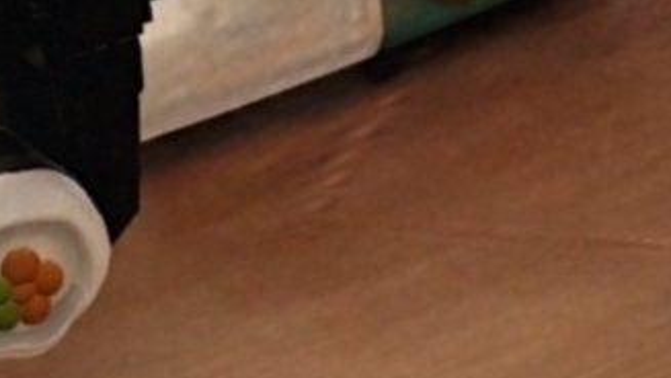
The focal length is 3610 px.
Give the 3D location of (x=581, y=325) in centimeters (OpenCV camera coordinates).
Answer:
(4.1, 2.3, 59.5)

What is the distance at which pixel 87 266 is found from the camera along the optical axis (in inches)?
21.36

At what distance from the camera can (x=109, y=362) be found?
60.1 cm

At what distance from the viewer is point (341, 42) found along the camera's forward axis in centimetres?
68.2

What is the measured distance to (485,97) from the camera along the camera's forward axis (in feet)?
2.226

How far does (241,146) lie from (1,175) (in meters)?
0.138

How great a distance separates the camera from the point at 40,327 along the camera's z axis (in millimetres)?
544

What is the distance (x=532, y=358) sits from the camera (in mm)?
587

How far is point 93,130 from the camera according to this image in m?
0.543

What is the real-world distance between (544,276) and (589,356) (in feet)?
0.097

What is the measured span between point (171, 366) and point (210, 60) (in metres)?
0.086

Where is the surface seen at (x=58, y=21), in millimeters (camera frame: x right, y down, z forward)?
(-41, -25, 531)

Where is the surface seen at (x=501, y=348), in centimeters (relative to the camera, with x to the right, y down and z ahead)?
(2.7, 2.6, 59.1)

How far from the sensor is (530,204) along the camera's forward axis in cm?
63.7

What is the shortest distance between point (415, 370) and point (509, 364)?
1.5 centimetres

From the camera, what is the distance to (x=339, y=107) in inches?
26.80
